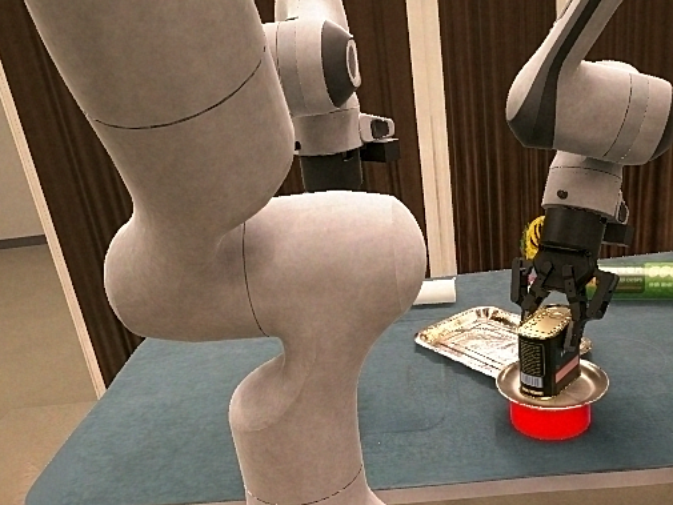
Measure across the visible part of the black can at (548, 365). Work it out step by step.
Actual size ~ 12.7 cm
Endpoints: (546, 305), (550, 399)
Apparent size = sqrt((550 - 546)**2 + (399 - 305)**2) = 94 px
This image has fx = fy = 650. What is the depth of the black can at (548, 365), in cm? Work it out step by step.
Distance from the camera = focal length * actual size / apparent size = 650 * 12.7 / 94 = 87.8 cm
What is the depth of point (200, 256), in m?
0.43
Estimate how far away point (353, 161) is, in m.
0.80
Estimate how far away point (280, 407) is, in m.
0.52
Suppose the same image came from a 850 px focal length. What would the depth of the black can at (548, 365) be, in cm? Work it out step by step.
Distance from the camera = focal length * actual size / apparent size = 850 * 12.7 / 94 = 114.8 cm
